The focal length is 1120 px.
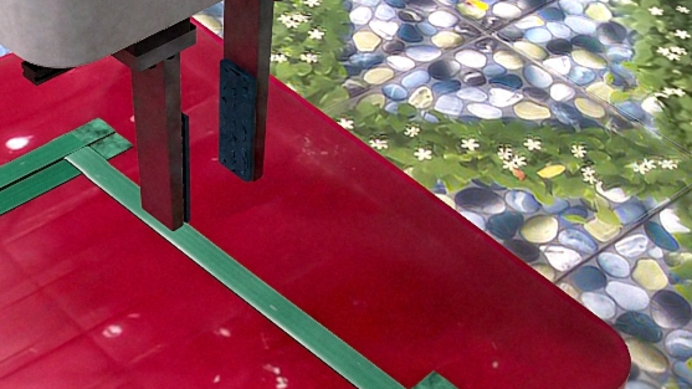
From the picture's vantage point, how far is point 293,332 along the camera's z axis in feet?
1.71

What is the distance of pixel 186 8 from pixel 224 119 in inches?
3.91

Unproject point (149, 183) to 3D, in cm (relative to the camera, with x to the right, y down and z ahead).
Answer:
(-7.6, -0.4, 42.9)

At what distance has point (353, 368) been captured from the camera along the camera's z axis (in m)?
0.51

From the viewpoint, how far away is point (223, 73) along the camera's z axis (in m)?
0.44

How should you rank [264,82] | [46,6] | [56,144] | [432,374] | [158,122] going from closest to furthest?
[46,6] → [158,122] → [264,82] → [432,374] → [56,144]

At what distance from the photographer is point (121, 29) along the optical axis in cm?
33.8

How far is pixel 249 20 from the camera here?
0.41 metres

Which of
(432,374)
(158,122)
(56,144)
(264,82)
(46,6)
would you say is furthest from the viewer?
(56,144)

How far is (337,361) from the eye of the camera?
1.669 ft

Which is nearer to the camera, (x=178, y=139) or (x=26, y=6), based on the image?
(x=26, y=6)

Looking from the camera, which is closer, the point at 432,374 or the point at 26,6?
the point at 26,6

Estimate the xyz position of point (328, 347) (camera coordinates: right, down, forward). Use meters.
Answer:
(-0.008, 0.070, 0.514)

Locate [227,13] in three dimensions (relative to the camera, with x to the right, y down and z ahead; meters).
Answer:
(-0.044, -0.068, 0.421)

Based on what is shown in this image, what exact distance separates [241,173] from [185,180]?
0.04 m

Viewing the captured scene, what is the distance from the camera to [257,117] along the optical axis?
44.0cm

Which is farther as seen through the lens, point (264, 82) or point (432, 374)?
point (432, 374)

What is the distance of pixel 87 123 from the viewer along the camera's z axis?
2.033ft

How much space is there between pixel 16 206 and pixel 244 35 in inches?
8.16

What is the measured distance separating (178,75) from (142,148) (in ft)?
0.14

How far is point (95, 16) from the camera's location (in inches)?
12.88

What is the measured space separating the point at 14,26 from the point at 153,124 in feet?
0.28

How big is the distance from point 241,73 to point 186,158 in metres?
0.04
